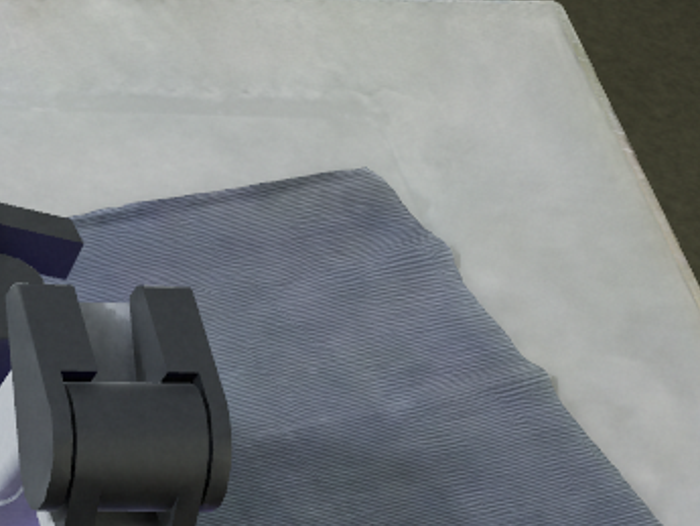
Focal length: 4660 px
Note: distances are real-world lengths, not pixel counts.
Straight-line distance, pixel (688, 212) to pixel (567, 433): 1.52 m.
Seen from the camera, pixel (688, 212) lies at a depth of 4.49 m.
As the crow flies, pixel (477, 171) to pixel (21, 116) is 0.32 m.
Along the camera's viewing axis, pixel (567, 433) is 2.99 m out.
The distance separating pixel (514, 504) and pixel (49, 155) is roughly 0.41 m.
